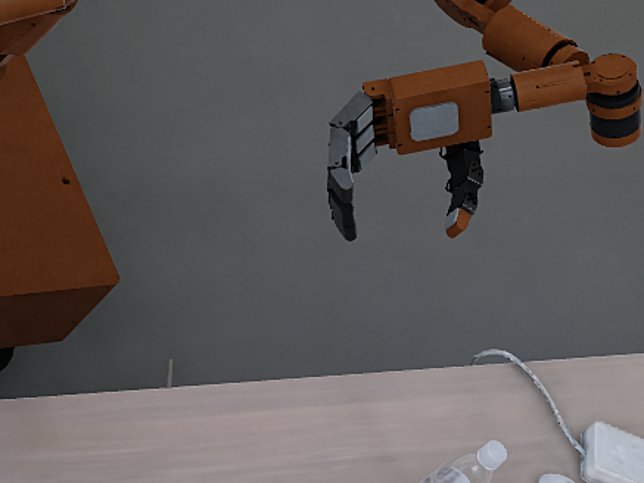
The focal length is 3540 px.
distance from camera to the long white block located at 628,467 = 4.41 meters
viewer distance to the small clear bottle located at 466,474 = 4.10 meters
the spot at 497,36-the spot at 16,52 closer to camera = The spot at 16,52
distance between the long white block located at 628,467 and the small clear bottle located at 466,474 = 0.38 meters
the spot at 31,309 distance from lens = 4.72 meters
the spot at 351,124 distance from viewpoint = 4.40 meters
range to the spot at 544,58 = 4.54 meters
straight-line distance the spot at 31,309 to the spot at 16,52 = 0.81 meters
